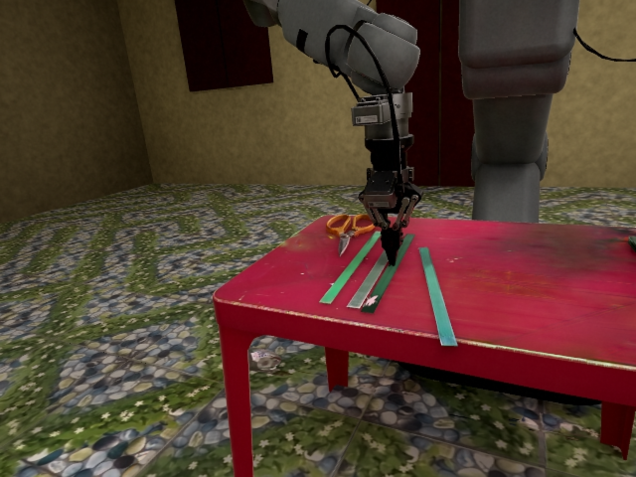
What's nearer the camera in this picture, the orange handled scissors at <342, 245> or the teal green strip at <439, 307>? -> The teal green strip
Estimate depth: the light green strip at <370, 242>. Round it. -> About 77 cm
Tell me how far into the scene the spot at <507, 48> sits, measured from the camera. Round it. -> About 80 cm
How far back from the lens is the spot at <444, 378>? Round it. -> About 107 cm
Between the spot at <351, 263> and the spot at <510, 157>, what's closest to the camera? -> The spot at <351, 263>
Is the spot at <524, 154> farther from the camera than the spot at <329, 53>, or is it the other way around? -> The spot at <524, 154>
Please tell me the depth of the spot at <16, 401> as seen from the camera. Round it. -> About 122 cm
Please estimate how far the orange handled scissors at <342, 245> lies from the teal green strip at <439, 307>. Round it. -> About 26 cm
